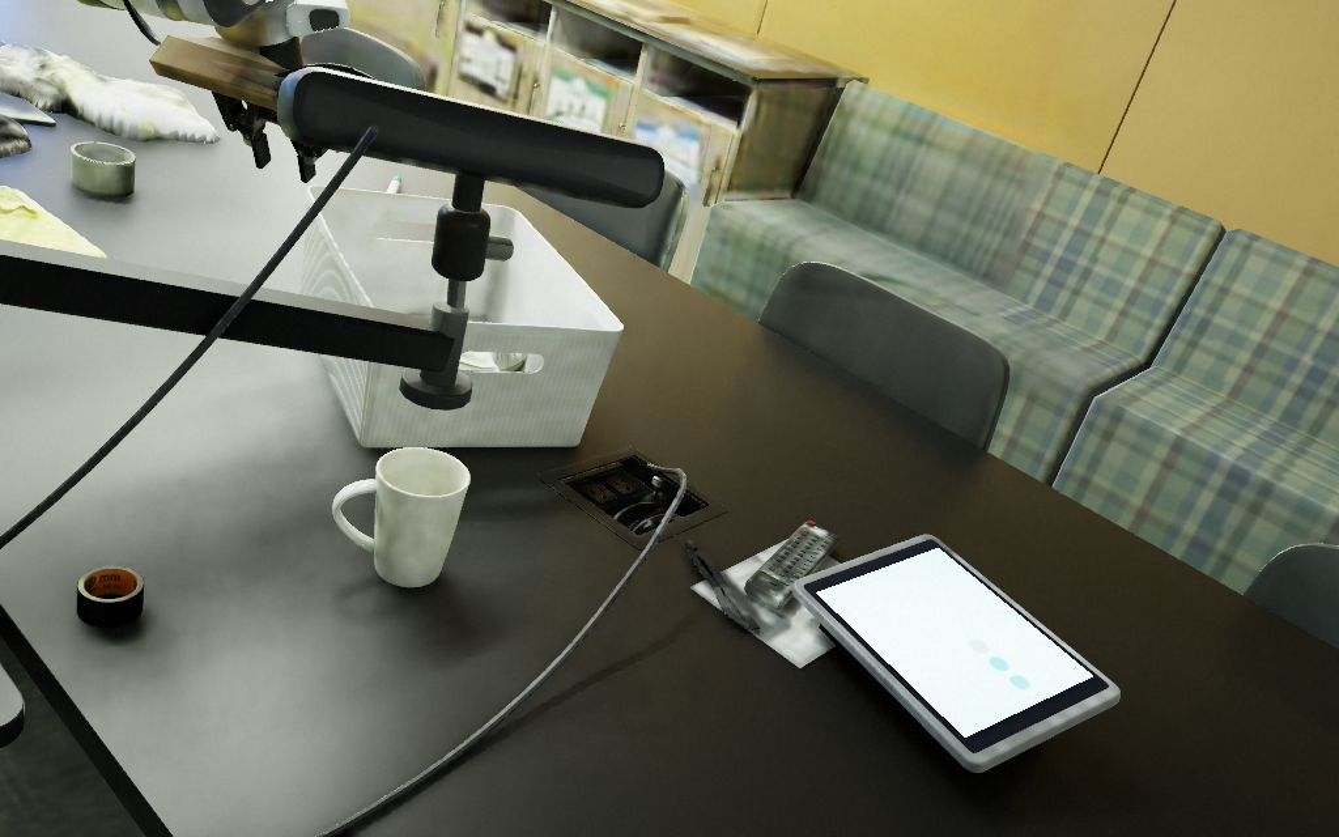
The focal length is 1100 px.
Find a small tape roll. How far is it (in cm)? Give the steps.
Location: (127, 614)
Endpoints: (110, 564), (110, 627)
Span in pixels = 627 - 564 = 63 px
Physical span ~ 5.3 cm
Depth = focal length * physical span / span in pixels = 1100 * 5.3 / 63 = 92.5 cm
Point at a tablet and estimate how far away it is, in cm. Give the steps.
Location: (923, 617)
Endpoints: (869, 554), (1047, 740)
Span in pixels = sqrt((1047 - 869)**2 + (740 - 554)**2) = 257 px
Physical span ~ 26.0 cm
Depth = focal length * physical span / span in pixels = 1100 * 26.0 / 257 = 111.3 cm
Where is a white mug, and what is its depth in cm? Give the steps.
Location: (415, 519)
Endpoints: (376, 570), (417, 447)
Span in pixels = sqrt((417 - 376)**2 + (570 - 447)**2) = 130 px
Physical span ~ 11.7 cm
Depth = focal length * physical span / span in pixels = 1100 * 11.7 / 130 = 99.0 cm
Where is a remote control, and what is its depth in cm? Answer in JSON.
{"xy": [810, 548], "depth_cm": 120.7}
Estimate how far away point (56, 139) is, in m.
1.746
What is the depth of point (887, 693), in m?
1.036
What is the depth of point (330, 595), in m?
0.961
